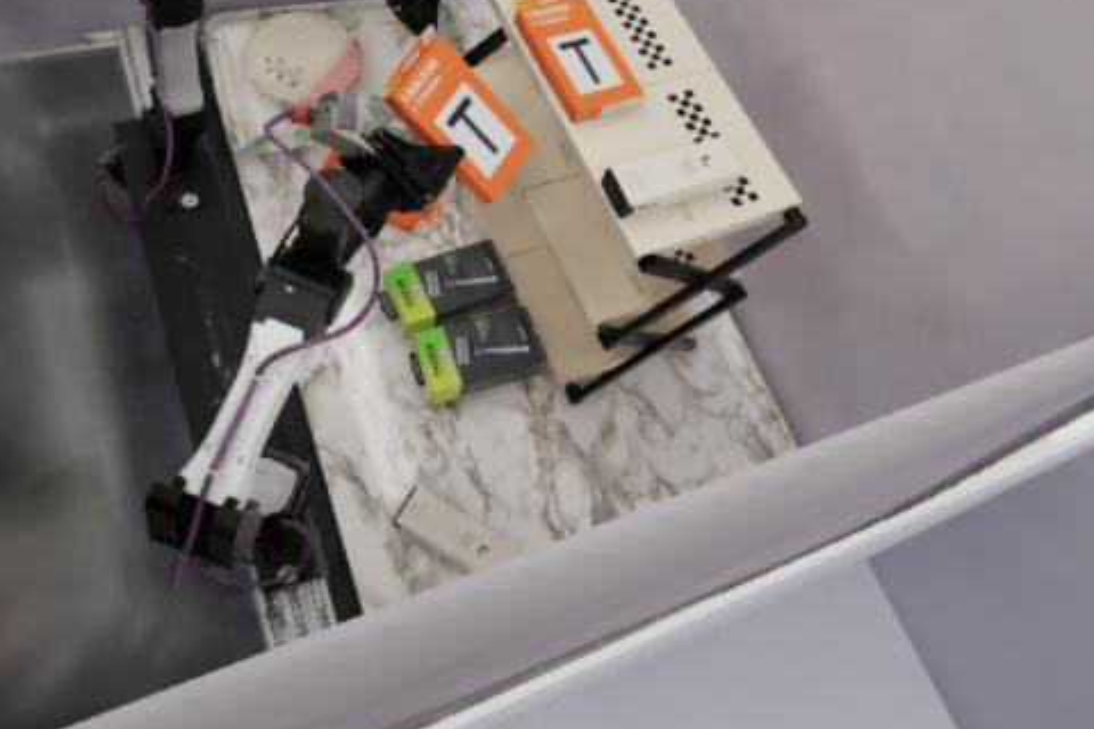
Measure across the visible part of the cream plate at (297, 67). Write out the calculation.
Real size ≈ 21.1 cm
Opposite edges: (239, 59), (364, 59)
Apparent size = 364 - 239 = 125 px
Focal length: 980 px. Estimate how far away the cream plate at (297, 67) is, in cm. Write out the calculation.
Distance from the camera = focal length · real size / apparent size = 980 · 21.1 / 125 = 165.4 cm
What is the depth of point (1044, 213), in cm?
103.5
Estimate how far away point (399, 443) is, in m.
1.434
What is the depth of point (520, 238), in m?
1.622
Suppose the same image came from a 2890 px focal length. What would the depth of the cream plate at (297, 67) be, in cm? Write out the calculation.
Distance from the camera = focal length · real size / apparent size = 2890 · 21.1 / 125 = 487.8 cm
